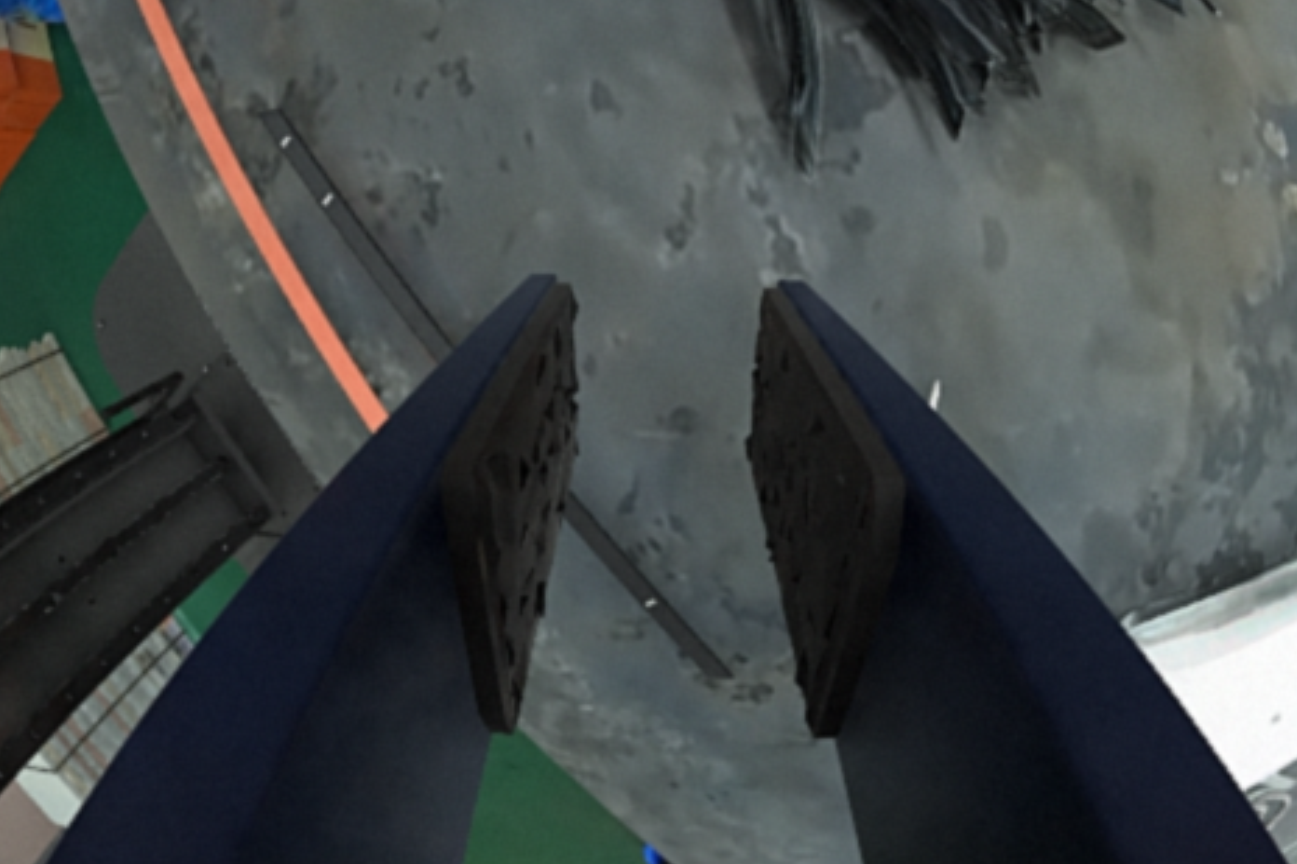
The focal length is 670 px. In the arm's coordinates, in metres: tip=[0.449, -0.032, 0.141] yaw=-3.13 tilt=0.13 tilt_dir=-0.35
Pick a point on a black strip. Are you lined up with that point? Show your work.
Black strip: at (403, 303)
Going straight down, the gripper lands at: (699, 280)
Error right in the picture ≈ -0.075 m
Error up in the picture ≈ -0.006 m
Picture right, in the arm's axes = (cos(yaw), sin(yaw)) = (cos(-3.13), sin(-3.13)) = (-1.000, -0.012)
Picture up, in the arm's axes = (-sin(yaw), cos(yaw)) = (0.012, -1.000)
Move = error right · picture right + error up · picture up = -0.075 · (-1.000, -0.012) + (-0.006) · (0.012, -1.000) = (0.075, 0.007) m
New position = tip + move = (0.449, -0.032) + (0.075, 0.007) = (0.524, -0.025) m
Distance to move = √(0.075² + 0.007²) = 0.075 m
Lined up (within 0.02 m)? 0.075 ≥ 0.02, so no
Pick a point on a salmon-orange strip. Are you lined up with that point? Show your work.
Salmon-orange strip: at (219, 152)
Going straight down, the gripper lands at: (699, 280)
Error right in the picture ≈ -0.137 m
Error up in the picture ≈ 0.040 m
Picture right, in the arm's axes = (cos(yaw), sin(yaw)) = (cos(-3.13), sin(-3.13)) = (-1.000, -0.012)
Picture up, in the arm's axes = (-sin(yaw), cos(yaw)) = (0.012, -1.000)
Move = error right · picture right + error up · picture up = -0.137 · (-1.000, -0.012) + 0.040 · (0.012, -1.000) = (0.137, -0.038) m
New position = tip + move = (0.449, -0.032) + (0.137, -0.038) = (0.586, -0.070) m
Distance to move = √(0.137² + (-0.038)²) = 0.142 m
Lined up (within 0.02 m)? 0.142 ≥ 0.02, so no
